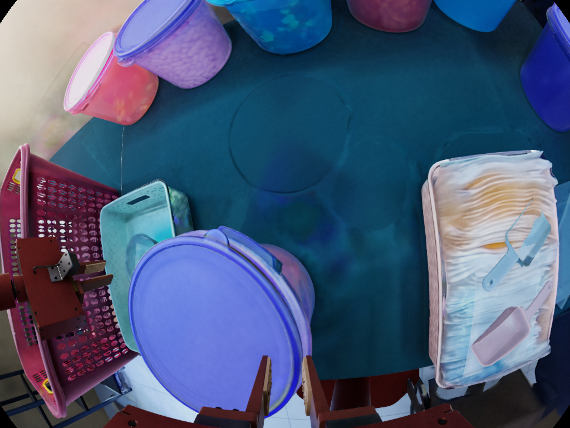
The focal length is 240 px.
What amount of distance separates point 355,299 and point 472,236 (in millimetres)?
194

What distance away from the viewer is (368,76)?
1.139 ft

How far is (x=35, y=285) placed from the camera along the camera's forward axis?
0.558ft

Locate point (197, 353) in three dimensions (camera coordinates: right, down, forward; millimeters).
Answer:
(-87, 138, 196)

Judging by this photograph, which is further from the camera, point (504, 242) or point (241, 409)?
point (504, 242)

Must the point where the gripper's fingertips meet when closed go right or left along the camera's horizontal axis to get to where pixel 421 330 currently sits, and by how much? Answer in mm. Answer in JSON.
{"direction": "right", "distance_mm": 216}

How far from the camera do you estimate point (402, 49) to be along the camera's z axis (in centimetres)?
32.9

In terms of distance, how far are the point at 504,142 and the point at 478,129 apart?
58 millimetres

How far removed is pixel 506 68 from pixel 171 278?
0.666 meters

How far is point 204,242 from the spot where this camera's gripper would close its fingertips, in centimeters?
12.2

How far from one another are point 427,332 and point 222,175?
44.3cm

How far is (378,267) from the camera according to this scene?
32.9cm

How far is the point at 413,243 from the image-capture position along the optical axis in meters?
0.316

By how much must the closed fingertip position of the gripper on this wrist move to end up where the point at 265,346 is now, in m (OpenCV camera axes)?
(-0.017, 0.002, 0.036)

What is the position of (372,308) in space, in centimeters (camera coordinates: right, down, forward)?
(13.4, 14.5, 32.7)

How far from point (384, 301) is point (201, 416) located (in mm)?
318

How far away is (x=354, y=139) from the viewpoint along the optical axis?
0.350 meters

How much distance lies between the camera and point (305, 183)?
1.211ft

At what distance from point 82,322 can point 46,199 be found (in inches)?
10.39

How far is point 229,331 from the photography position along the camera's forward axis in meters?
0.187

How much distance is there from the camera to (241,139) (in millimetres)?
407

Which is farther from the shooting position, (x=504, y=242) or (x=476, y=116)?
(x=476, y=116)

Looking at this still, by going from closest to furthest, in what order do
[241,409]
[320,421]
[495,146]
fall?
[320,421], [241,409], [495,146]

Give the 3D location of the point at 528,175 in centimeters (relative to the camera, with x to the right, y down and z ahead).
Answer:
(31.5, -4.9, 18.6)

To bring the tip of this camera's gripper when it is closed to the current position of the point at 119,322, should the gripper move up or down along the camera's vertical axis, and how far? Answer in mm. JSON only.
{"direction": "down", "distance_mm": 127}

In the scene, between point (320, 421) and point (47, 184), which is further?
point (47, 184)

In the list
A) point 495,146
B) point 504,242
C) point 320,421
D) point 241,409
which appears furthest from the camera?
point 495,146
